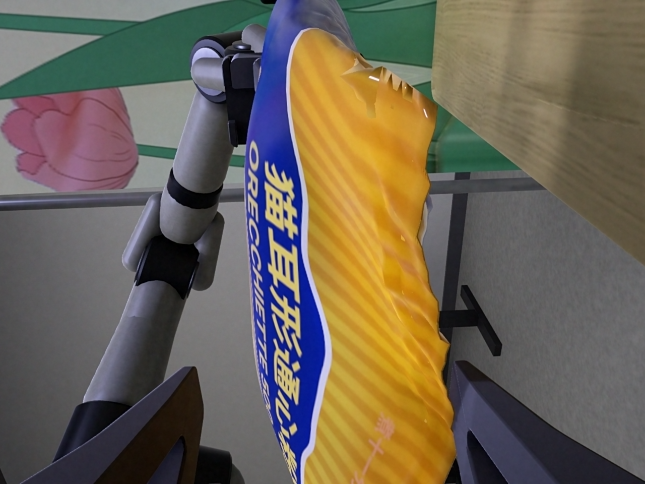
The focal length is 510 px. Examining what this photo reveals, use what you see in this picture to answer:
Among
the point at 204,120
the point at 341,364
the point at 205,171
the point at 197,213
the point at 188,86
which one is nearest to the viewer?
the point at 341,364

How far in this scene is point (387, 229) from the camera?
0.082 meters

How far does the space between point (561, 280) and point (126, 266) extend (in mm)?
1627

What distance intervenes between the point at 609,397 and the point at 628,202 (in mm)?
1552

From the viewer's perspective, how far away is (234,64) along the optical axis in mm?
343

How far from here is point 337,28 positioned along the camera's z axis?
0.141m

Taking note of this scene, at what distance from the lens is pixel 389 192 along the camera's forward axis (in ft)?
0.237

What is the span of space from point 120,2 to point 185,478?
65.2 cm

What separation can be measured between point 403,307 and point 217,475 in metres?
0.500

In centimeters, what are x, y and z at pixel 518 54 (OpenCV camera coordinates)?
(15.9, -15.2, 41.1)

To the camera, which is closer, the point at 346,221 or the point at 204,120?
the point at 346,221

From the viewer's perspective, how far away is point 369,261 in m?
0.109

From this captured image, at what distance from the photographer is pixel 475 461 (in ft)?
0.328

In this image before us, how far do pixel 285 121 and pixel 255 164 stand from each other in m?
0.032

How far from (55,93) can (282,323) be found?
0.640m

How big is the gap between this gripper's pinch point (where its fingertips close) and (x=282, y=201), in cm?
5.2

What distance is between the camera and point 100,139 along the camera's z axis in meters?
0.706

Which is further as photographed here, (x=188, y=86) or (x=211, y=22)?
(x=188, y=86)

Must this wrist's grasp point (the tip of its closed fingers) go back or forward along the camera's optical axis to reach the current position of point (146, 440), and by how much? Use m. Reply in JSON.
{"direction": "back", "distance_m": 0.032}

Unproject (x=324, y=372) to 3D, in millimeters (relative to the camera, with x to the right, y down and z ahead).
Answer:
(1, 39, 153)

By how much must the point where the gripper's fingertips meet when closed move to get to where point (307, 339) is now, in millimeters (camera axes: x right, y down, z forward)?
(-5, -3, 40)

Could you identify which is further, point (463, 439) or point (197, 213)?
point (197, 213)

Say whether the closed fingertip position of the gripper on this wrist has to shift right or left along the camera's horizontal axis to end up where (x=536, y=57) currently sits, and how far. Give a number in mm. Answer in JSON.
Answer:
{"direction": "right", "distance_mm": 160}

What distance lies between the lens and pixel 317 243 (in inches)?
5.22

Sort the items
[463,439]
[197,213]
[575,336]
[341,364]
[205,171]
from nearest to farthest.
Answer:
[463,439] → [341,364] → [205,171] → [197,213] → [575,336]

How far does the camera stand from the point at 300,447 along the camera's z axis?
17.3cm

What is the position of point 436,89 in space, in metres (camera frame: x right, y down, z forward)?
(0.148, -0.198, 0.661)
